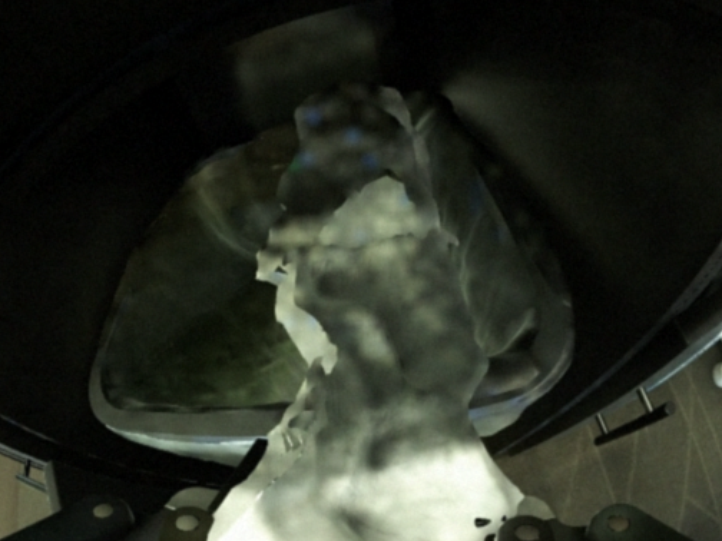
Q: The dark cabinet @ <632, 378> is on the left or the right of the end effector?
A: right
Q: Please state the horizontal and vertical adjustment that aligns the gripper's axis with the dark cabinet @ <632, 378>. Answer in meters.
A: right by 0.187m and down by 0.018m
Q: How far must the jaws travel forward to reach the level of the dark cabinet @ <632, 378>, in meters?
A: 0.082m
